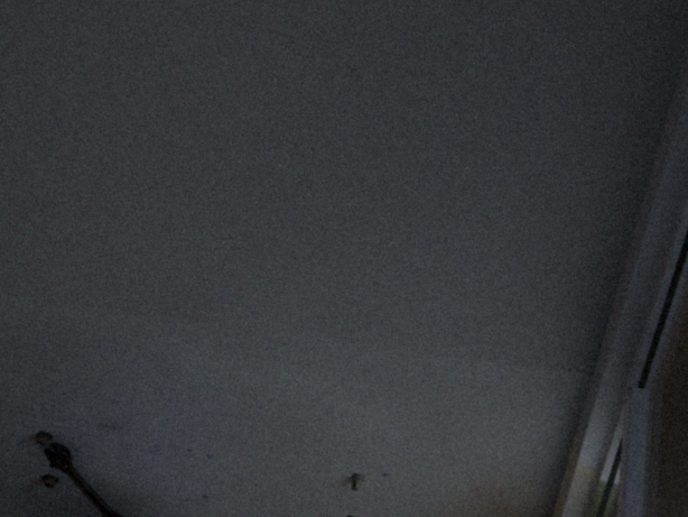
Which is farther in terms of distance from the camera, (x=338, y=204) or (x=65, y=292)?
(x=65, y=292)

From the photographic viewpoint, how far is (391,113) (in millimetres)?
2971

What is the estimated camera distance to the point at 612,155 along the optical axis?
2.99 metres

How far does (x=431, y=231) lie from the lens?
3155 millimetres

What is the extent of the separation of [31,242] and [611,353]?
2.738ft

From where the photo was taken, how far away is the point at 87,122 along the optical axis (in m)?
3.06

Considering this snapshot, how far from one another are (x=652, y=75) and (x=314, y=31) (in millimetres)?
420

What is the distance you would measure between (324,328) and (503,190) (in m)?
0.43

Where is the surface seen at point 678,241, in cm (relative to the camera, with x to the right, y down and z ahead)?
(42.9, -2.1, 298.0)

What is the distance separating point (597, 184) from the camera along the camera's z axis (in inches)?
119.52

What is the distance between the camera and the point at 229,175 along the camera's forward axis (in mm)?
3109

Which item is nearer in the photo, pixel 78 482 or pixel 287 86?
pixel 287 86

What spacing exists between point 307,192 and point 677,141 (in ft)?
1.74

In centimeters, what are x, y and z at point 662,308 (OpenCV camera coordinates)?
(42.5, 6.7, 309.2)

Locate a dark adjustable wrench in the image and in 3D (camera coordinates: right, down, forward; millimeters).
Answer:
(63,462), at (-452, 328, 3698)

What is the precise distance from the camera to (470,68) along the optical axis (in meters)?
2.89

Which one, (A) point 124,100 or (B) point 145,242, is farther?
(B) point 145,242

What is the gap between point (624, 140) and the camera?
296.1cm
